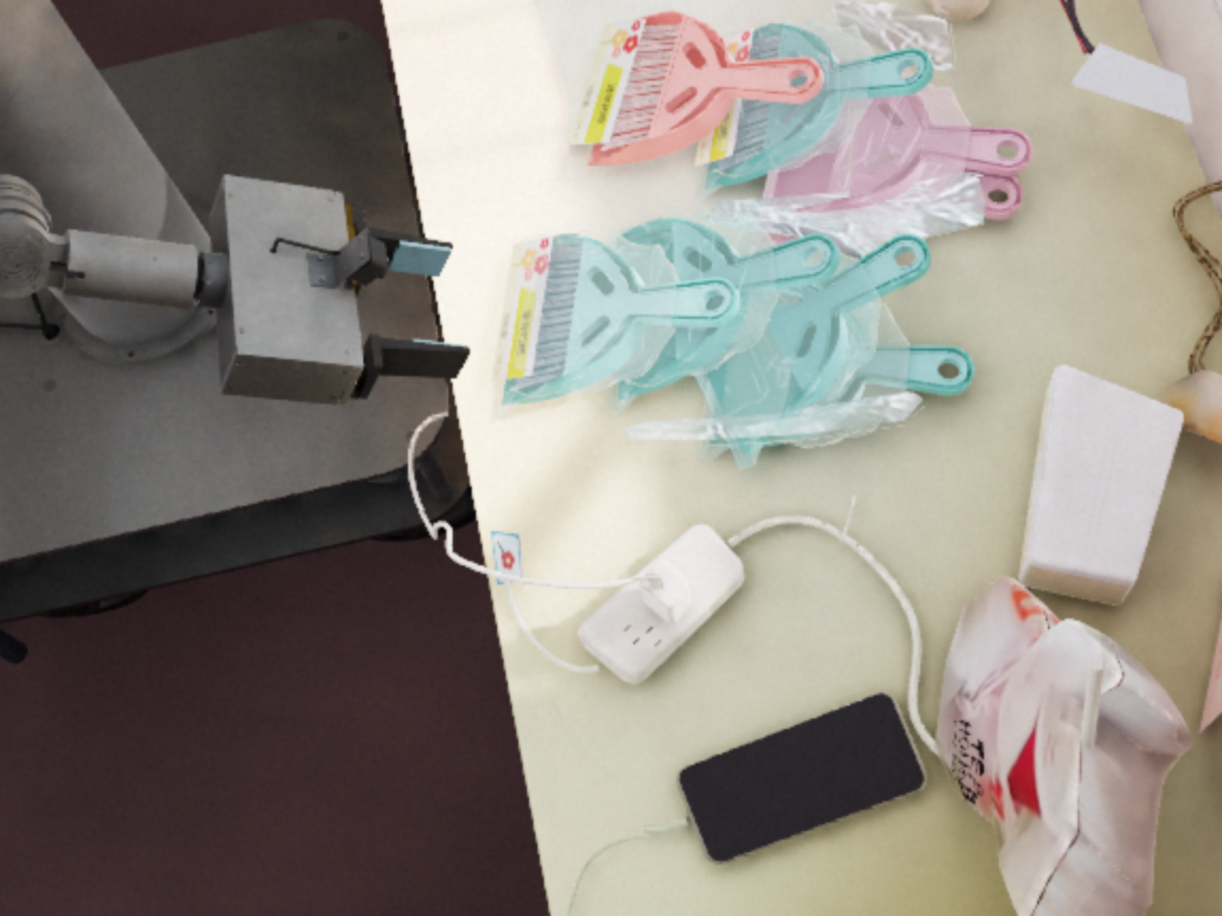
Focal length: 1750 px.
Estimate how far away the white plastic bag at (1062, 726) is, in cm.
110.9
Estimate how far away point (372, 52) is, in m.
1.87
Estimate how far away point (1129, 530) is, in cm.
119.3
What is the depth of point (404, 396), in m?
1.71
